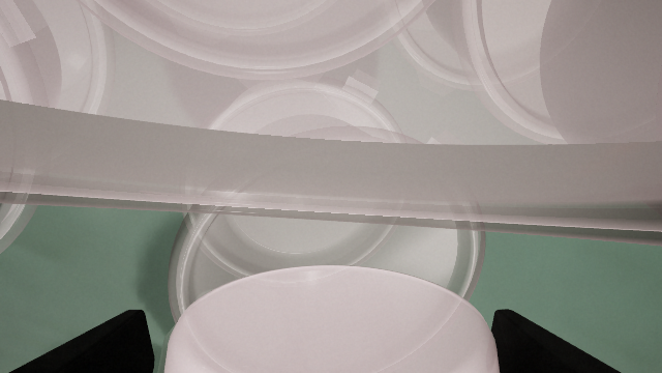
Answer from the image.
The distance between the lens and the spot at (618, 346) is 28.8cm.
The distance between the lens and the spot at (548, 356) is 6.3cm.
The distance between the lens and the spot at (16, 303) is 17.9cm.
